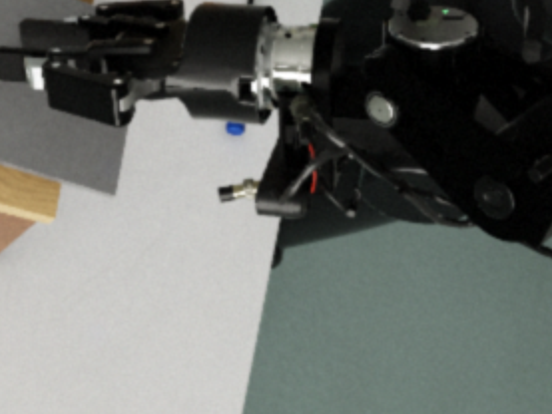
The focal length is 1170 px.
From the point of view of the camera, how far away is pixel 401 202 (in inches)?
48.70

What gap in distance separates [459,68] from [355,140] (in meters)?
0.083

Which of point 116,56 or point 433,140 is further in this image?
point 116,56

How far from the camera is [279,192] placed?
739mm

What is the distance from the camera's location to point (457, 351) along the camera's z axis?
205.0cm

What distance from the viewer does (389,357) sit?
1975 mm

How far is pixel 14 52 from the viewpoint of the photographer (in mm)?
736

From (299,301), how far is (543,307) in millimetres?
528

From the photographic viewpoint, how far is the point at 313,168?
0.705 meters

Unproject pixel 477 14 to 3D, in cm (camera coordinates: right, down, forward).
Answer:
(20.0, -19.1, 115.3)

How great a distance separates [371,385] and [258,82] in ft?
4.273

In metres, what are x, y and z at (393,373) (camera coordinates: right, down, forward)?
(0.197, 0.277, 1.970)

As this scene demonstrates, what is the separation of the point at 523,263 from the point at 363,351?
417mm

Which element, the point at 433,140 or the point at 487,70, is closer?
the point at 433,140

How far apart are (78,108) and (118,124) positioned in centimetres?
2.9

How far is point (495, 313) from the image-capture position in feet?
6.952

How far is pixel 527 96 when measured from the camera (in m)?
0.719

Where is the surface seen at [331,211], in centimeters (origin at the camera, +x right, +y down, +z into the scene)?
(6.3, 0.5, 132.1)

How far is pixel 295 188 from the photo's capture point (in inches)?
28.00

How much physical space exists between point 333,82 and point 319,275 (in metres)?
1.256
